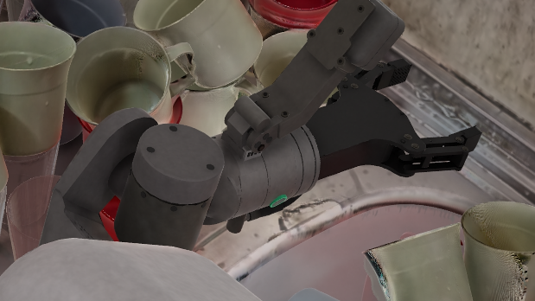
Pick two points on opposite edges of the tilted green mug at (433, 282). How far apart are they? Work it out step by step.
Physical size ≈ 6.9 cm
Opposite edges: (385, 297), (466, 273)
Size in the image = √((466 - 385)² + (297 - 273)²) = 84 px
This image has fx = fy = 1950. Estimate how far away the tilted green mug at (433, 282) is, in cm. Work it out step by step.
Depth = focal length · physical size / size in the image = 1950 · 6.9 / 84 = 160.2 cm
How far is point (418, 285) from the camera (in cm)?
158.0
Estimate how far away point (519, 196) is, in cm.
168.0
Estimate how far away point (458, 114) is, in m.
1.72
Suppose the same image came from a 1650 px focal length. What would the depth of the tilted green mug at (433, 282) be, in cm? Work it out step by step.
Depth = focal length · physical size / size in the image = 1650 · 6.9 / 84 = 135.5 cm
